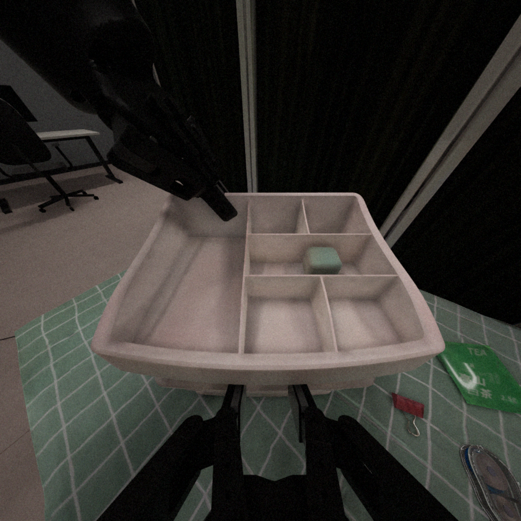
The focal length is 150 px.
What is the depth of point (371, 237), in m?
0.142
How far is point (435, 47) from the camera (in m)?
0.313
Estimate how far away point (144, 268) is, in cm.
12.4
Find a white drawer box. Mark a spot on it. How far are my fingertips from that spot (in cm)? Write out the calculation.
Where the fingertips would meet: pixel (267, 387), depth ~ 13.1 cm
White drawer box: pixel (262, 327), depth ~ 12.0 cm
Forward = object depth - fingertip depth = 12.0 - 13.1 = -1.1 cm
Right of the fingertips ~ -0.4 cm
Down from the fingertips ~ -5.7 cm
Distance = sqrt(forward**2 + right**2 + down**2) = sqrt((-1.1)**2 + (-0.4)**2 + (-5.7)**2) = 5.8 cm
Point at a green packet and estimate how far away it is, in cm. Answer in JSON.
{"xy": [502, 392], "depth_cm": 23.2}
